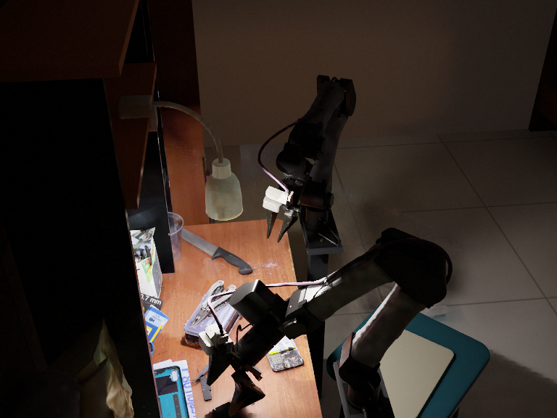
Need the closer of the white paper sheet seen at (158,365) and the teal rounded panel seen at (461,384) to the camera. Use a full sentence.
=> The nearer to the camera, of the white paper sheet seen at (158,365) and the teal rounded panel seen at (461,384), is the white paper sheet.
Estimate how far from the lens point (184,30) is. Use a full sentence.
=> From the viewpoint of this photo, point (184,30) is 164 centimetres away.
If you stretched a string from the knife seen at (244,267) straight to the teal rounded panel seen at (461,384), how long would it be? Use a full sentence.
=> The distance from the knife seen at (244,267) to the teal rounded panel seen at (461,384) is 64 centimetres.
For this photo, is the knife seen at (244,267) or point (112,205) closer to the camera? Use a full sentence.
=> Comparing how far the knife seen at (244,267) and point (112,205) are from the camera, the nearer is point (112,205).
Point (101,83) — depth? Use a full sentence.
=> From the look of it, point (101,83) is 80 centimetres from the camera.
Please determine how far apart point (115,363) and point (101,83) are. Use a full sentence.
=> In the real scene, point (115,363) and point (101,83) are separated by 46 centimetres, point to point.
